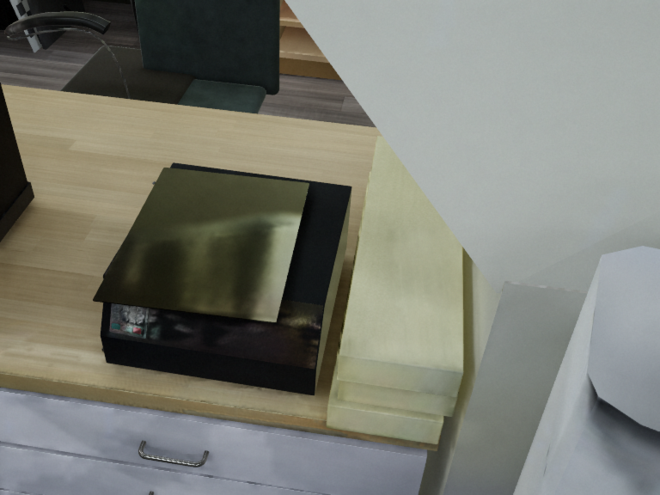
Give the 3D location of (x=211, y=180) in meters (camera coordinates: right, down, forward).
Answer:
(-0.194, -0.109, 1.162)

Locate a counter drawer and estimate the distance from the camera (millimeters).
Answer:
[244, 441], 1066 millimeters

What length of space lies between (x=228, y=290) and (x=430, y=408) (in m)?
0.319

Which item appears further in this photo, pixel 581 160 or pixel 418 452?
pixel 418 452

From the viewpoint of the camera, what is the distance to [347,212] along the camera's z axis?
118.2cm

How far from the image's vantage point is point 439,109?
0.678 m

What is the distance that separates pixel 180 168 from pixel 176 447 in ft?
1.508

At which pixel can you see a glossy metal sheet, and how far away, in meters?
(250,244), 1.043 meters

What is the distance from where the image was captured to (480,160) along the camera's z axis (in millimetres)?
707

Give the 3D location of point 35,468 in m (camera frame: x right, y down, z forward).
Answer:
(-0.498, 0.375, 1.199)

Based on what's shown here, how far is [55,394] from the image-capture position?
1.065 meters

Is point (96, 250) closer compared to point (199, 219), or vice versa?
point (199, 219)

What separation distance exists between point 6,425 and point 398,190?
2.438ft

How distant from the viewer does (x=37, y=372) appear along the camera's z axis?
1059mm

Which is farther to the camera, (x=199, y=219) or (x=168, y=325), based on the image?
(x=199, y=219)

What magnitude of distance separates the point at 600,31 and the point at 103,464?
980mm

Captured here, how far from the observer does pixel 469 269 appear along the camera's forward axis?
1.103 m

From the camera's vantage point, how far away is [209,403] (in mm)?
1028

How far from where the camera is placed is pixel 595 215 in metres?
0.729
